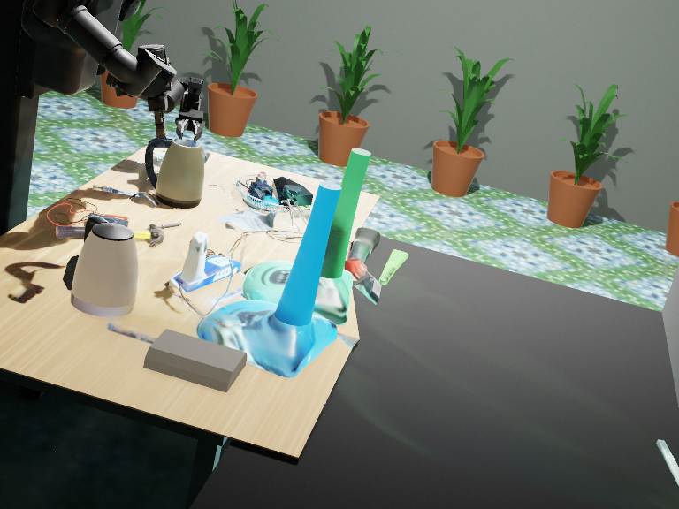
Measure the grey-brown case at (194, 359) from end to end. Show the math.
True span ≈ 21.7 cm
Opposite edges: (149, 346), (239, 373)
Span in pixels = √((239 − 149)² + (373 − 346)²) = 94 px
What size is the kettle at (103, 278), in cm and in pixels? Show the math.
True span ≈ 23.3 cm
Opposite edges: (89, 314), (124, 226)
Span in pixels = √((124 − 89)² + (314 − 226)²) = 95 px
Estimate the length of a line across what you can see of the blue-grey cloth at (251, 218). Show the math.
True span ≈ 16.9 cm
Opposite edges: (222, 216), (273, 221)
Span in pixels = √((273 − 222)² + (221 − 216)²) = 51 px
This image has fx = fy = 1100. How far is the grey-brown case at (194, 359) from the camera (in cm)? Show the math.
Distance from the camera = focal length × true span ÷ span in pixels = 1100 × 21.7 ÷ 94 = 253.9 cm
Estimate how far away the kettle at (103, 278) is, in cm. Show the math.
Distance from the camera = focal length × true span ÷ span in pixels = 1100 × 23.3 ÷ 95 = 269.8 cm
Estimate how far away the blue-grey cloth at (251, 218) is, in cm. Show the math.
Distance from the camera = focal length × true span ÷ span in pixels = 1100 × 16.9 ÷ 51 = 364.5 cm
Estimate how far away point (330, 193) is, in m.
2.582
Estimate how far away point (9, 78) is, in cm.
330.5
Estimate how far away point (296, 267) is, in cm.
266.1
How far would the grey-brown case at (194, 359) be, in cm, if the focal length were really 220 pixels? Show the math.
Distance from the camera = focal length × true span ÷ span in pixels = 220 × 21.7 ÷ 94 = 50.8 cm
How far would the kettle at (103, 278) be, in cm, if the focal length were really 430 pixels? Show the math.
Distance from the camera = focal length × true span ÷ span in pixels = 430 × 23.3 ÷ 95 = 105.5 cm
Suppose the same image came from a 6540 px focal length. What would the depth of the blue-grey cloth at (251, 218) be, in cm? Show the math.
Distance from the camera = focal length × true span ÷ span in pixels = 6540 × 16.9 ÷ 51 = 2167.2 cm
